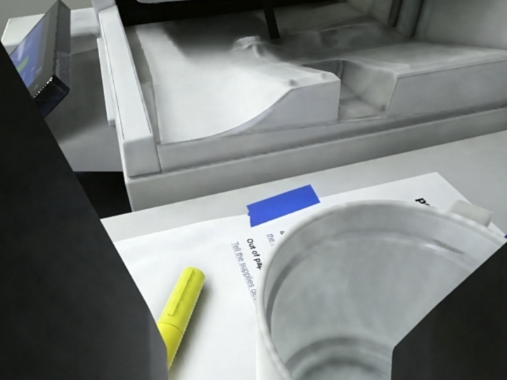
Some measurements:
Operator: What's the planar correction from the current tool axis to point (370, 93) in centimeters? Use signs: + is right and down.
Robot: [11.7, -11.7]
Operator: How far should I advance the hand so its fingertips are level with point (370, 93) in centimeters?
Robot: 31.1
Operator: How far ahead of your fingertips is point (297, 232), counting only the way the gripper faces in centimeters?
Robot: 6.4
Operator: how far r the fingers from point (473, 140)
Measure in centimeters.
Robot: 38.4
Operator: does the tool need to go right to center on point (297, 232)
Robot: yes
